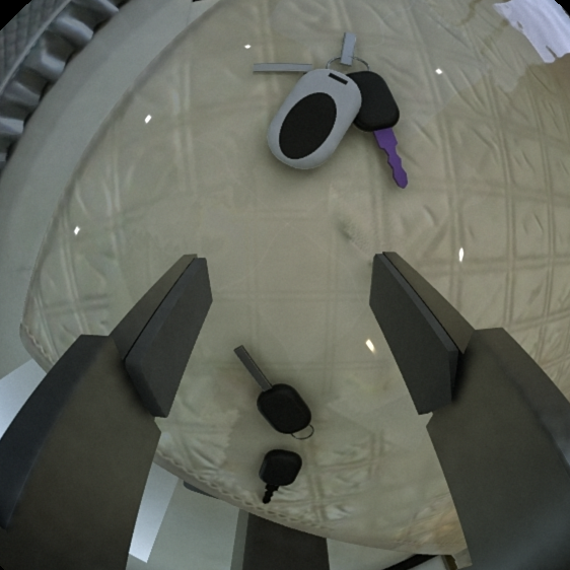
The distance between the lens and the black car key at pixel [289, 466] is 15.4cm.
The camera is separated from the black key fob at pixel [284, 415] by 14.4cm.
Between the point at [305, 109] and the point at [436, 395], the one closer to the camera is the point at [436, 395].
The distance from the black car key at pixel [289, 466] to the point at [305, 109] is 20.7cm.
Looking through the camera, the point at [54, 403] is about 2.1cm away.
Straight-line distance, the black key fob at pixel [284, 415] to the point at [20, 421]: 14.3cm.
Of the point at [367, 113] and the point at [390, 261], the one in front from the camera's view is the point at [390, 261].
The point at [53, 395] appears at a camera distance of 2.2cm.
